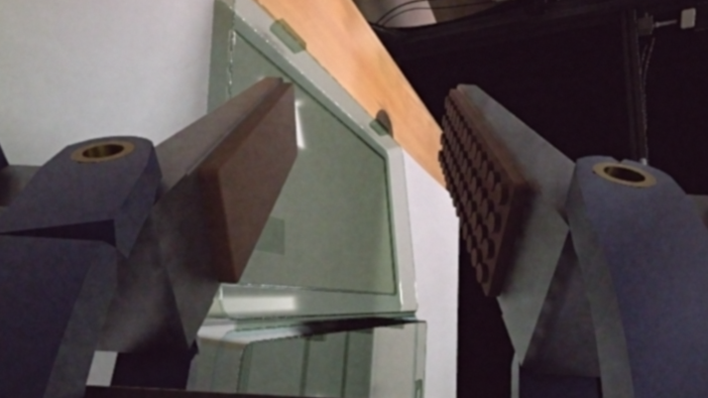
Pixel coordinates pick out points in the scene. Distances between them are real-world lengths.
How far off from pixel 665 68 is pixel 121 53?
1.551m

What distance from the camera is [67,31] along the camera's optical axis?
0.382 feet

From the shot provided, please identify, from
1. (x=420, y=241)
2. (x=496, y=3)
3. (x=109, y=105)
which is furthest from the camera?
(x=496, y=3)

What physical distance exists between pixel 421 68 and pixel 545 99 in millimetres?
569

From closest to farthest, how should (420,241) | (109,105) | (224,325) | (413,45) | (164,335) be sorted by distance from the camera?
(164,335), (109,105), (224,325), (420,241), (413,45)

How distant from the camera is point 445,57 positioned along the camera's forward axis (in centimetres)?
166.5

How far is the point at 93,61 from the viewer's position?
123 millimetres

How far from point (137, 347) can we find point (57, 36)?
10.8cm

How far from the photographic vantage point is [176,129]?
14.8 centimetres

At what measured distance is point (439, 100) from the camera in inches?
60.70

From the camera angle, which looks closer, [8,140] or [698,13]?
[8,140]

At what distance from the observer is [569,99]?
1321 mm

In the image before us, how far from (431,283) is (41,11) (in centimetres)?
40.8

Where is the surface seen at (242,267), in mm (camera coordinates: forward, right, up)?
(64, -18, -11)

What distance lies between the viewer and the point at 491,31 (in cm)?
127.7

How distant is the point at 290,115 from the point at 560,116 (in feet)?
4.738

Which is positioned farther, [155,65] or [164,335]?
[155,65]

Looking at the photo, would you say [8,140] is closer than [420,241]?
Yes

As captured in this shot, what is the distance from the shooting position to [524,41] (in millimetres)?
1436

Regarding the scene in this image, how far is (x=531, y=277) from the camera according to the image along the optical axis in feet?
0.161

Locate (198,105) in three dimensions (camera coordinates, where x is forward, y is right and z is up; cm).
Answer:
(15.8, -6.2, 3.8)

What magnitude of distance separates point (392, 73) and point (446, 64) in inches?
52.31

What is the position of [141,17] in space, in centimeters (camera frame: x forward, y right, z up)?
(13.7, -7.4, 6.3)
